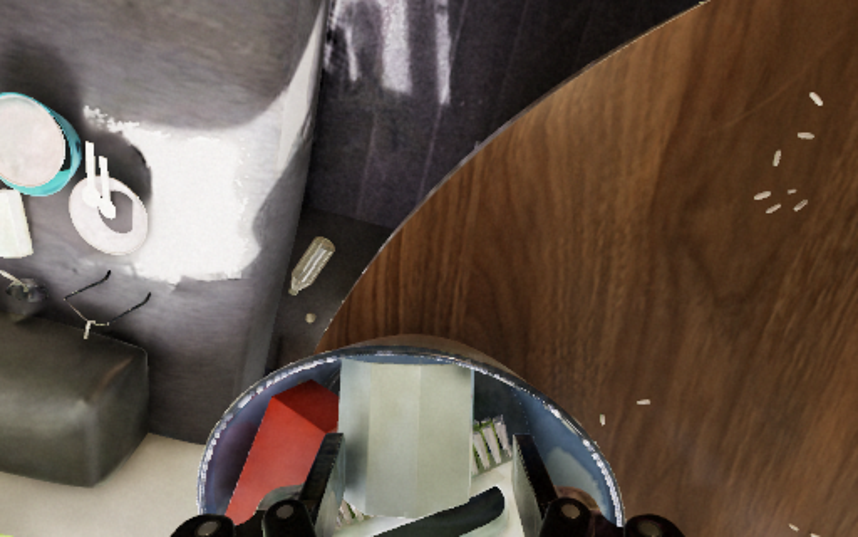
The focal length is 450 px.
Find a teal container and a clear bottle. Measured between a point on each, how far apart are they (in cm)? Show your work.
Teal container: at (34, 121), depth ~ 84.0 cm
Clear bottle: at (320, 250), depth ~ 129.7 cm
Offset in the image plane ~ 48.0 cm
Depth offset = 129.7 - 84.0 = 45.7 cm
Straight-line distance = sqrt(offset in the image plane**2 + depth offset**2) = sqrt(48.0**2 + 45.7**2) = 66.3 cm
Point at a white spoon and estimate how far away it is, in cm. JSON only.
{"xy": [89, 190], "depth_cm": 88.1}
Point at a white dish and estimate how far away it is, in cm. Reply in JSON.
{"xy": [84, 215], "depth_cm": 91.2}
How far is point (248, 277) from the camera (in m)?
1.001
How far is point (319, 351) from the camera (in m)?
0.237
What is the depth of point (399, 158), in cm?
125.5
